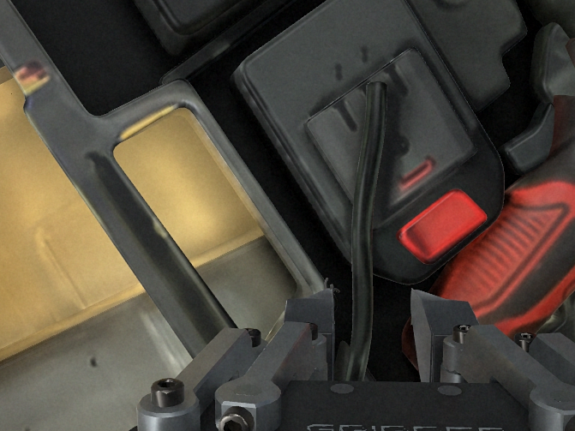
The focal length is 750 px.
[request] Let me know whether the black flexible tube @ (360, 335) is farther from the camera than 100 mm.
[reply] Yes
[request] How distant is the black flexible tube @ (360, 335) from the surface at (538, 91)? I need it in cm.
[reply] The direct distance between the surface at (538, 91) and the black flexible tube @ (360, 335) works out to 13 cm.
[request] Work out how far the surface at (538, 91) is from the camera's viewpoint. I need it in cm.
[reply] Seen from the camera, the surface at (538, 91) lies at a depth of 31 cm.
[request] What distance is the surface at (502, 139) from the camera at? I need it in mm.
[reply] The surface at (502, 139) has a depth from the camera of 332 mm.
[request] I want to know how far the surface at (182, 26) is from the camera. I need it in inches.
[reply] The distance between the lens and the surface at (182, 26) is 10 in.
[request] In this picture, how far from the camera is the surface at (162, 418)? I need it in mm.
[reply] The distance between the lens and the surface at (162, 418) is 117 mm.
